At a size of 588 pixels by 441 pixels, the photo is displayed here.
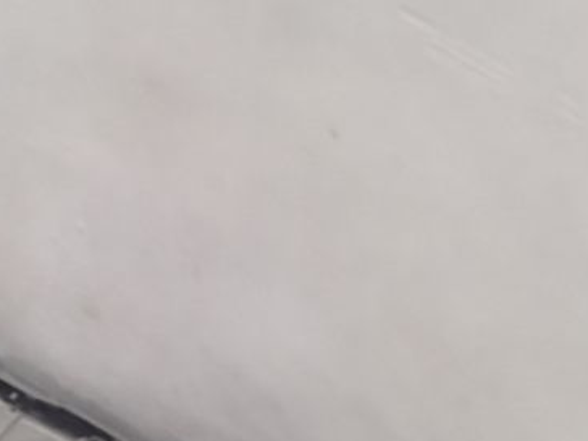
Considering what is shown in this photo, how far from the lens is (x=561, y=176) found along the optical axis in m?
1.238

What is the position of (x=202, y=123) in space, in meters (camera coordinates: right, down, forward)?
(-0.030, -0.032, 1.342)

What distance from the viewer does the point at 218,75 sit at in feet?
4.333

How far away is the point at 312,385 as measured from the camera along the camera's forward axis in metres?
1.385

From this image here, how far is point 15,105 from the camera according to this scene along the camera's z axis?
1407 mm

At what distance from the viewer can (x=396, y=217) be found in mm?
1302

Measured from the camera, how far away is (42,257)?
4.756 ft

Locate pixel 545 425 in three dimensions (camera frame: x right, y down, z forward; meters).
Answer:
(0.081, 0.066, 1.313)

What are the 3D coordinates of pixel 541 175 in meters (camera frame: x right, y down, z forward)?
(0.076, -0.014, 1.244)

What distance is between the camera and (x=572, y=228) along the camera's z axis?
1.248 m

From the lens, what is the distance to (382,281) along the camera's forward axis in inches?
52.23

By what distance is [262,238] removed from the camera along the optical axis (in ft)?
4.449
